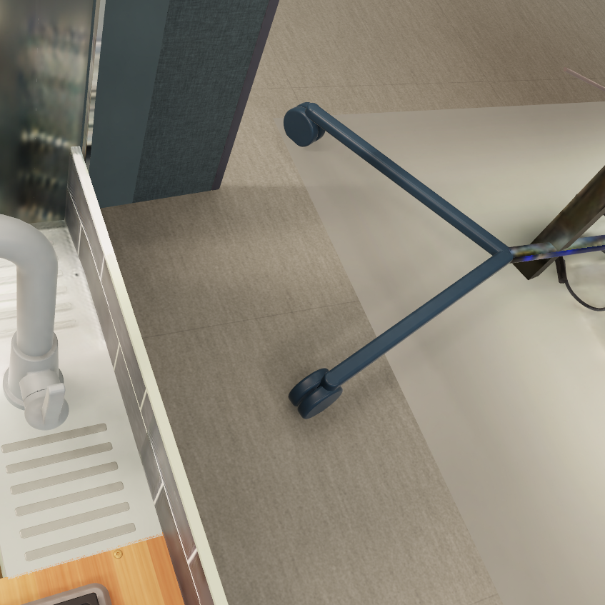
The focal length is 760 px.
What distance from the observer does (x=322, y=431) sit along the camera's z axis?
133.2 centimetres

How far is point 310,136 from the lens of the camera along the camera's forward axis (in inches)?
66.31

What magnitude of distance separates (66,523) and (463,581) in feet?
2.808

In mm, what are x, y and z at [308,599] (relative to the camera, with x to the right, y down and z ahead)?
(10, 462, 1159)

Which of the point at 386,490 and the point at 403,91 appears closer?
the point at 386,490

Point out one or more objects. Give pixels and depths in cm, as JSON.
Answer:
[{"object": "tap lever", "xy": [36, 412], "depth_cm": 58.0}]

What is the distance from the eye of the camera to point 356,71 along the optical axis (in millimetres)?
1941

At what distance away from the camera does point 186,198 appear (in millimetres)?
1536

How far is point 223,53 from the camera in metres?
1.269

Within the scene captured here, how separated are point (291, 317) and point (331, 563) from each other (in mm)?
468

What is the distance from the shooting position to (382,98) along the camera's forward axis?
191.3cm

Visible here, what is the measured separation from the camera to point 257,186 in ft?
5.301

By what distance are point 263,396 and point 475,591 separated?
0.485 metres

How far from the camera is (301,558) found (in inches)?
46.94

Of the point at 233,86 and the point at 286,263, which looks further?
the point at 286,263

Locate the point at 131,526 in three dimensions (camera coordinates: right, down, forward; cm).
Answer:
(-13.9, 18.2, 60.8)

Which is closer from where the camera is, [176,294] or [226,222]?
[176,294]

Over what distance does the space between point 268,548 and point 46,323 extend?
2.447 feet
